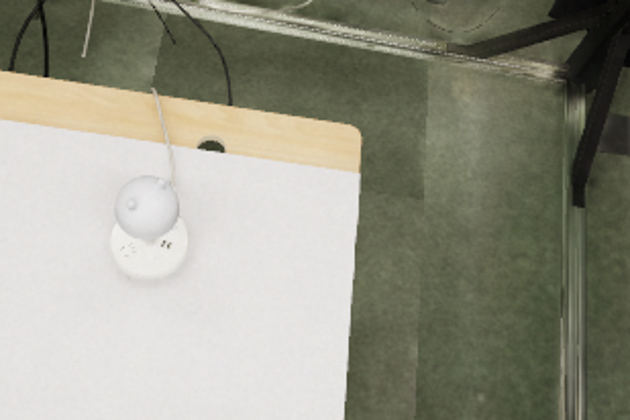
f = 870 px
<question>the white table lamp located at column 143, row 253 how wide
Answer in cm. A rough figure will do. Number only.</question>
<answer>11</answer>
<question>The white table lamp located at column 143, row 253 — depth? Answer in cm. A rough figure will do. Number only.</question>
<answer>131</answer>
